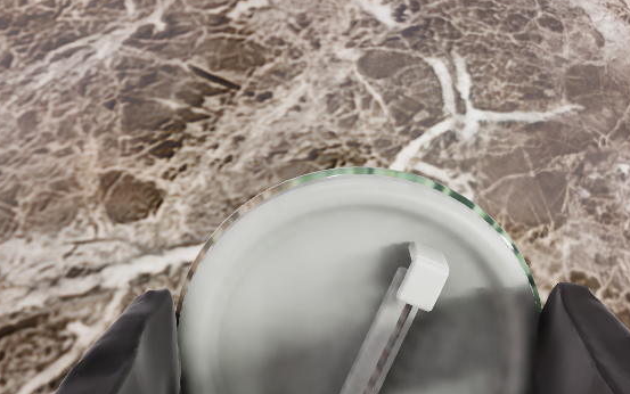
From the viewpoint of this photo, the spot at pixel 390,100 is 27.8 centimeters away.
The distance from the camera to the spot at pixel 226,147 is 25.0 centimeters.
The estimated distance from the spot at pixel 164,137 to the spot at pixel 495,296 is 16.3 centimeters.
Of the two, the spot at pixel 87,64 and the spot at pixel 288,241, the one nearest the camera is the spot at pixel 288,241.
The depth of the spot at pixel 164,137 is 24.5 centimeters.
